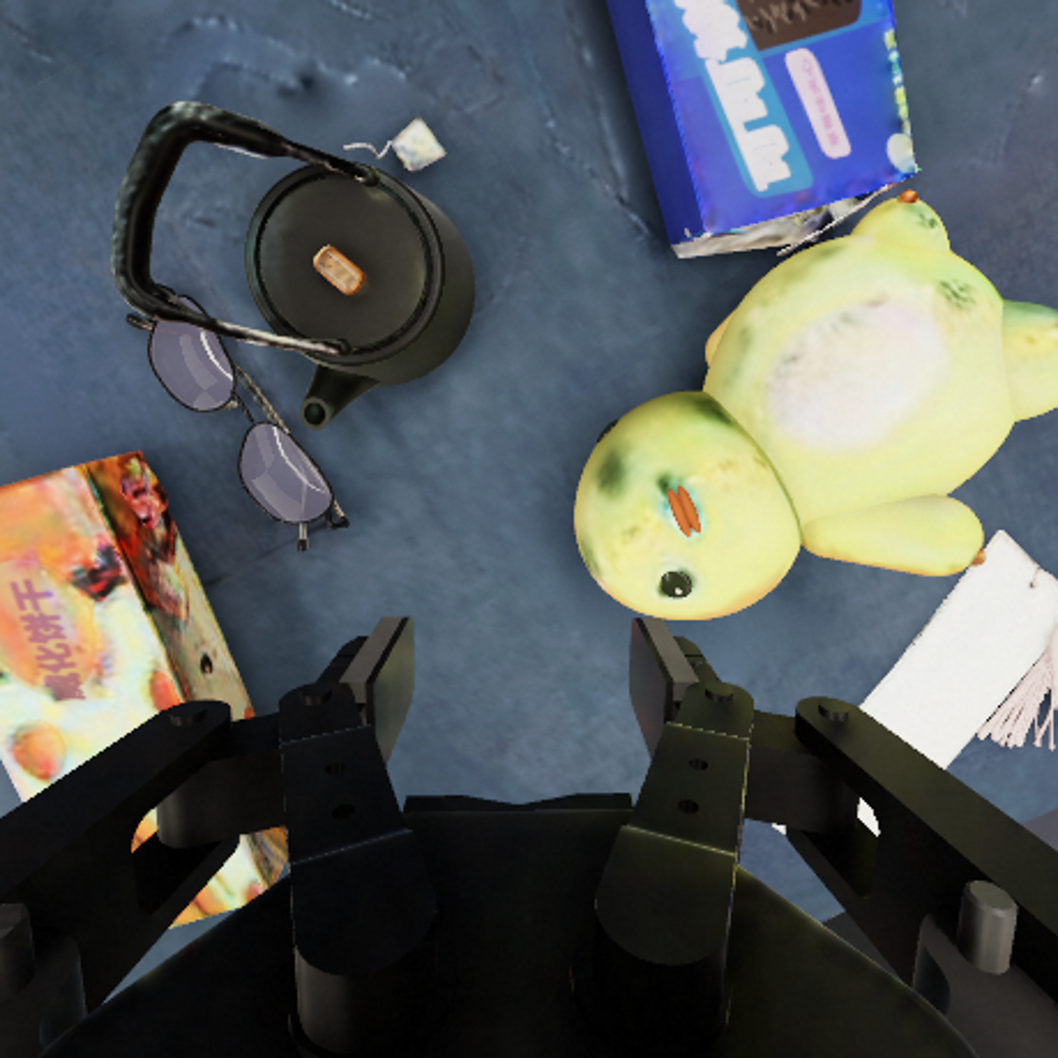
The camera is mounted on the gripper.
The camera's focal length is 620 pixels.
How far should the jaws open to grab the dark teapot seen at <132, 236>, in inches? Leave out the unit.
3.2

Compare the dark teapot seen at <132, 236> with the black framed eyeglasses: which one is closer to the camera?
dark teapot

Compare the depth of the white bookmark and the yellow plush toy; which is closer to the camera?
yellow plush toy

